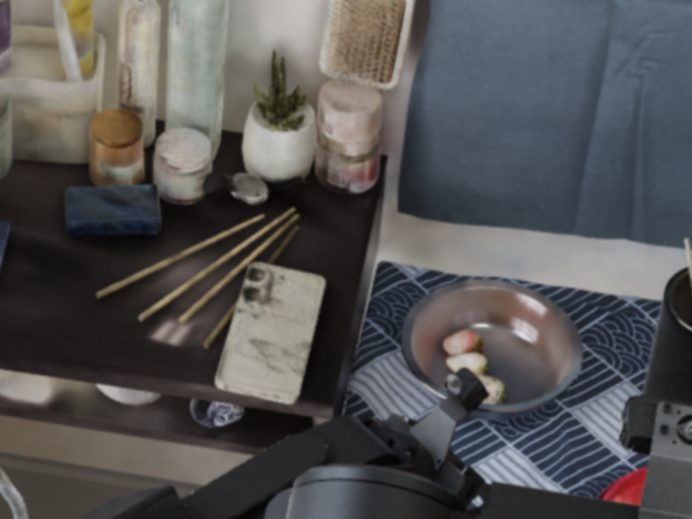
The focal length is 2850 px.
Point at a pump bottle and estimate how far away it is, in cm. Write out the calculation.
Position in the image: (142, 88)
Endpoints: (117, 49), (159, 51)
Size in pixels = √((159 - 117)² + (51 - 49)²) = 42 px
Actual size ≈ 4.0 cm
Depth = focal length · actual size / size in pixels = 2850 · 4.0 / 42 = 271.4 cm
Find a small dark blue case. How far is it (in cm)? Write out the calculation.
Position in the image: (81, 220)
Endpoints: (66, 210), (159, 208)
Size in pixels = √((159 - 66)² + (210 - 208)²) = 93 px
Actual size ≈ 8.9 cm
Depth = focal length · actual size / size in pixels = 2850 · 8.9 / 93 = 272.7 cm
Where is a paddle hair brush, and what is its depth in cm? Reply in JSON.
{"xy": [365, 26], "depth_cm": 273.8}
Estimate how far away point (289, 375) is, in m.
2.612
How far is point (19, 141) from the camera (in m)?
2.796
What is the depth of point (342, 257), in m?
2.752
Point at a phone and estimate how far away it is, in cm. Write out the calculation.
Position in the image: (256, 356)
Endpoints: (231, 323), (312, 342)
Size in pixels = √((312 - 231)² + (342 - 323)²) = 83 px
Actual size ≈ 7.7 cm
Depth = focal length · actual size / size in pixels = 2850 · 7.7 / 83 = 264.4 cm
